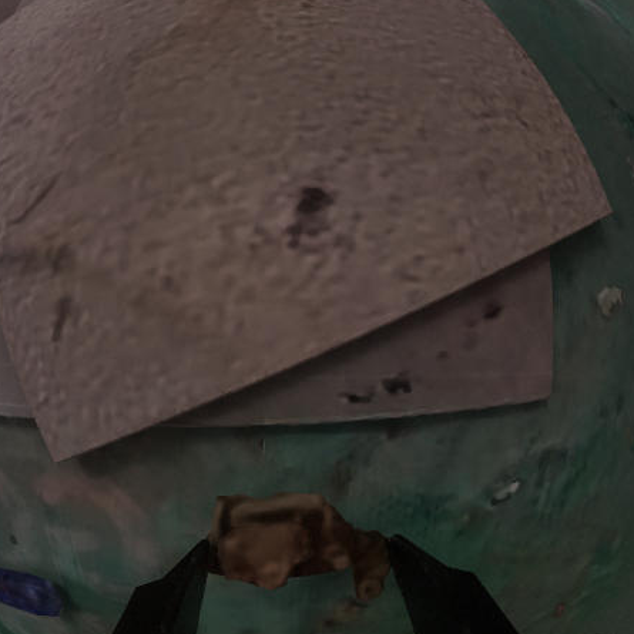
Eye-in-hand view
TCP correction for the white textured tile located at x=171, y=245: Left 45mm; up 99mm
Fingers up or down in cam image for the blue handled putty knife: Down
the blue handled putty knife offset left or right of the jaws: Left 162mm
the point at x=513, y=108 height off gripper centerline, wrist view: Up 176mm
left/right shift for the point at x=247, y=378: Left 18mm
hand lateral shift for the point at x=220, y=319: Left 27mm
vertical error from the gripper's centerline to the point at x=220, y=319, wrist view: Up 72mm
lateral correction for the point at x=513, y=108: Right 107mm
